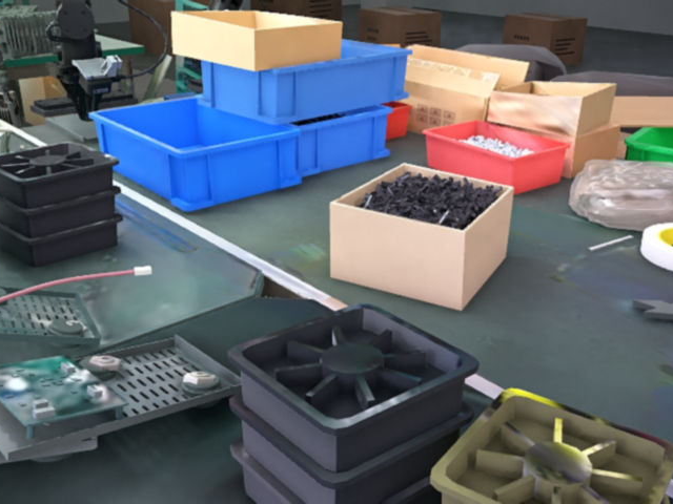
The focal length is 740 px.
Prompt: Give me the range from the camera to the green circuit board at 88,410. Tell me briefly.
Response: Its depth is about 50.5 centimetres.

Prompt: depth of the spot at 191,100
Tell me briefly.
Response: Approximately 128.5 centimetres.

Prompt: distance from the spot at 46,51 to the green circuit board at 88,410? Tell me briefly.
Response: About 203.5 centimetres, straight-line.

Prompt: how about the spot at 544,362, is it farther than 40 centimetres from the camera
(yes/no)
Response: yes

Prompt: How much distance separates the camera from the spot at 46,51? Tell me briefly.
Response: 227.2 centimetres or so.

